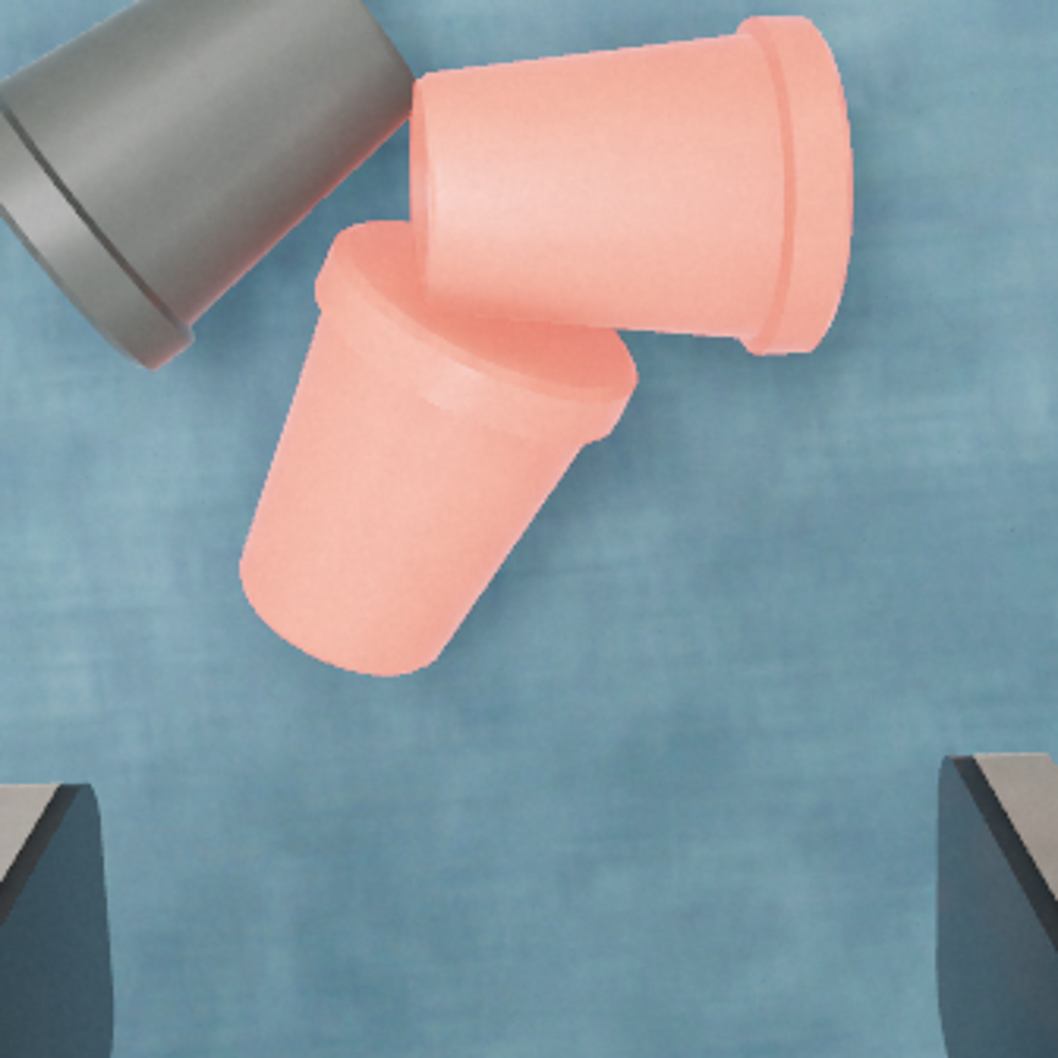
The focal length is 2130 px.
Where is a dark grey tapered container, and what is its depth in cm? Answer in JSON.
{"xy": [250, 67], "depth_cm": 17.5}
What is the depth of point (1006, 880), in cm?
12.7
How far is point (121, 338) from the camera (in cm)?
17.6
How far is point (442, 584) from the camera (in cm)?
18.7
